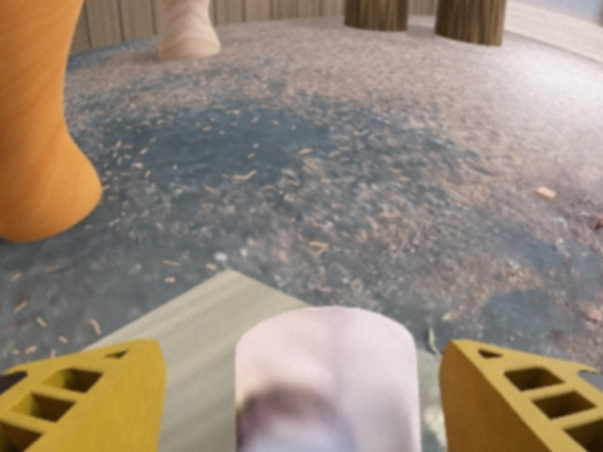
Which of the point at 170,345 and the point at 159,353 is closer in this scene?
the point at 159,353

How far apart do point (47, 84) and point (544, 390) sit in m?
0.61

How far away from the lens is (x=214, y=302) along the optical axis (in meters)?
0.19

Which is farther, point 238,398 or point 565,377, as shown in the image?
point 238,398

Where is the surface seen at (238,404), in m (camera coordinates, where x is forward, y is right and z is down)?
(0.107, -0.018, 0.051)

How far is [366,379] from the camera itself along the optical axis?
0.313ft

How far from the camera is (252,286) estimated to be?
0.651 feet

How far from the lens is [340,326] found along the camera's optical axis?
0.10 m

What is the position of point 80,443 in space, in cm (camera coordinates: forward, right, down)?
(4.9, -3.4, 3.4)

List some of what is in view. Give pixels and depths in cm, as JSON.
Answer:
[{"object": "small pale pink cylinder", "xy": [358, 409], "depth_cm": 9.0}]

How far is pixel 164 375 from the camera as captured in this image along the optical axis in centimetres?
9.5

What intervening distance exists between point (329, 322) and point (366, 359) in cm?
1.4

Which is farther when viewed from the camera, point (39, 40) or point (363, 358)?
point (39, 40)

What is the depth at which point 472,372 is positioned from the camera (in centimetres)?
7.6

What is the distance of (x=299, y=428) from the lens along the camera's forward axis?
8.7 centimetres

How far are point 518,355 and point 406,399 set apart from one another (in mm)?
34

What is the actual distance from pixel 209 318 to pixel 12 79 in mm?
459

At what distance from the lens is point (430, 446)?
12.9 centimetres
